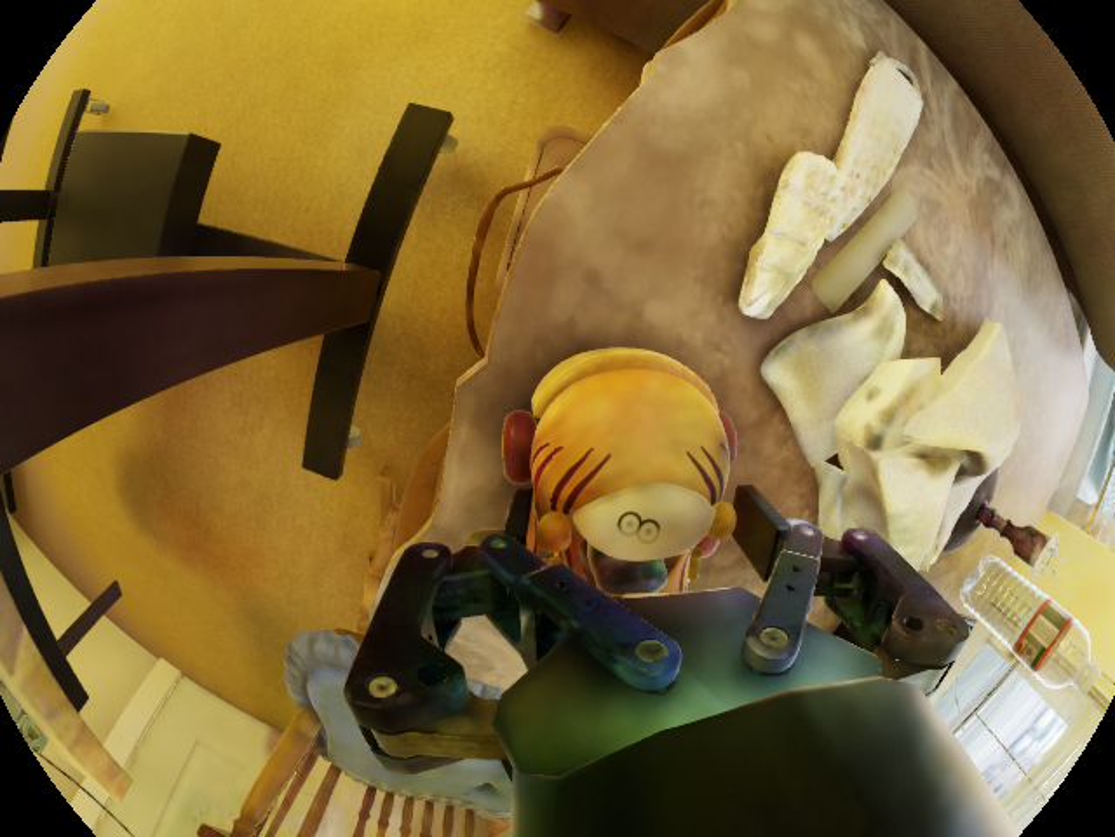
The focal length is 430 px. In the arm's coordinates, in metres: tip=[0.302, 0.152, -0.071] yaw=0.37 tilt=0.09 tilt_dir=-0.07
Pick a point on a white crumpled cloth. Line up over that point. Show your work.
White crumpled cloth: pixel (826, 377)
Spot straight below the gripper: (622, 477)
Gap right in the image ≈ 0.105 m
Gap up in the image ≈ 0.047 m
Image right, in the arm's axes = (cos(yaw), sin(yaw)) = (cos(0.37), sin(0.37)) = (0.932, 0.362)
Image up, in the arm's axes = (-sin(yaw), cos(yaw)) = (-0.362, 0.932)
Move = gap right * image right + gap up * image up = 0.105 * (0.932, 0.362) + 0.047 * (-0.362, 0.932) = (0.081, 0.082) m
New position = tip + move = (0.302, 0.152) + (0.081, 0.082) = (0.383, 0.234) m
Distance to move = sqrt(0.081^2 + 0.082^2) = 0.115 m
Lined up to begin with (within 0.02 m)? 0.115 >= 0.02, so no
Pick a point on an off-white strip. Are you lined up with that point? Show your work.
Off-white strip: pixel (880, 126)
Spot straight below the gripper: (622, 477)
Gap right in the image ≈ 0.148 m
Gap up in the image ≈ 0.189 m
Image right, in the arm's axes = (cos(yaw), sin(yaw)) = (cos(0.37), sin(0.37)) = (0.932, 0.362)
Image up, in the arm's axes = (-sin(yaw), cos(yaw)) = (-0.362, 0.932)
Move = gap right * image right + gap up * image up = 0.148 * (0.932, 0.362) + 0.189 * (-0.362, 0.932) = (0.070, 0.230) m
New position = tip + move = (0.302, 0.152) + (0.070, 0.230) = (0.372, 0.382) m
Distance to move = sqrt(0.070^2 + 0.230^2) = 0.240 m
Lined up (within 0.02 m)? 0.240 >= 0.02, so no
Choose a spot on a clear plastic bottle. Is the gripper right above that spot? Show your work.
Clear plastic bottle: pixel (993, 605)
Spot straight below the gripper: (622, 477)
Gap right in the image ≈ 0.382 m
Gap up in the image ≈ -0.156 m
Image right, in the arm's axes = (cos(yaw), sin(yaw)) = (cos(0.37), sin(0.37)) = (0.932, 0.362)
Image up, in the arm's axes = (-sin(yaw), cos(yaw)) = (-0.362, 0.932)
Move = gap right * image right + gap up * image up = 0.382 * (0.932, 0.362) + (-0.156) * (-0.362, 0.932) = (0.412, -0.007) m
New position = tip + move = (0.302, 0.152) + (0.412, -0.007) = (0.714, 0.145) m
Distance to move = sqrt(0.412^2 + (-0.007)^2) = 0.412 m
Lined up (within 0.02 m)? 0.412 >= 0.02, so no
